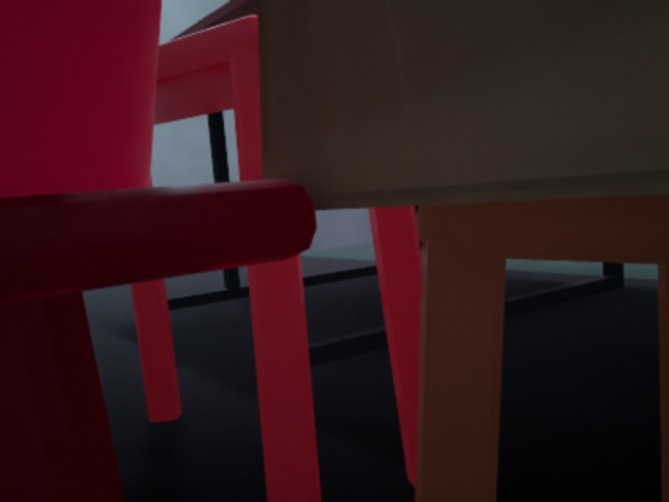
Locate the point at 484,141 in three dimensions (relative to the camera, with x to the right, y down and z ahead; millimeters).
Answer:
(56, -41, 253)

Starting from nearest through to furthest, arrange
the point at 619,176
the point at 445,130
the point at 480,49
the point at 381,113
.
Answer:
the point at 619,176, the point at 480,49, the point at 445,130, the point at 381,113

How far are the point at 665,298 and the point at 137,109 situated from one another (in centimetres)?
47.7

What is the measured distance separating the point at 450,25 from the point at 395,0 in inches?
1.30

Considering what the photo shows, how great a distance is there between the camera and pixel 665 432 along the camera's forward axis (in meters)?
0.619

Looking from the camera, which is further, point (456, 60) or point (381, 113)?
point (381, 113)

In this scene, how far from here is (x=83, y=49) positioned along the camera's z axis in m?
0.283

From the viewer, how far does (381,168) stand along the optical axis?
11.84 inches

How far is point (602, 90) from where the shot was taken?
0.213m

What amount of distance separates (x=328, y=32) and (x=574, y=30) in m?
0.132

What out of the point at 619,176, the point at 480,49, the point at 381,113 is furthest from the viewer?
the point at 381,113

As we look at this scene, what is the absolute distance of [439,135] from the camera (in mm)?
271

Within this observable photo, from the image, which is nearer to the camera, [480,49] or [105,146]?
[480,49]

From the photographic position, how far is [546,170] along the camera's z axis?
235 millimetres

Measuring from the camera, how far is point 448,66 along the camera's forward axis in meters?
0.261

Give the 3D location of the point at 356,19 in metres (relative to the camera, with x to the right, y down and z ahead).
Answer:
(0.010, -0.102, 0.299)

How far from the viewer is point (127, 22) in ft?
1.006

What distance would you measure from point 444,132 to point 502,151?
2.9 cm

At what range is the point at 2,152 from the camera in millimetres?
264

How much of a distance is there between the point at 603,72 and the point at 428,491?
0.272m

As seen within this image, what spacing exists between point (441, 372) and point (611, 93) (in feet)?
0.701

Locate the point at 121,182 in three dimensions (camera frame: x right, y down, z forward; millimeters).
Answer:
(-98, -32, 318)

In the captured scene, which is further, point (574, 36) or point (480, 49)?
point (480, 49)
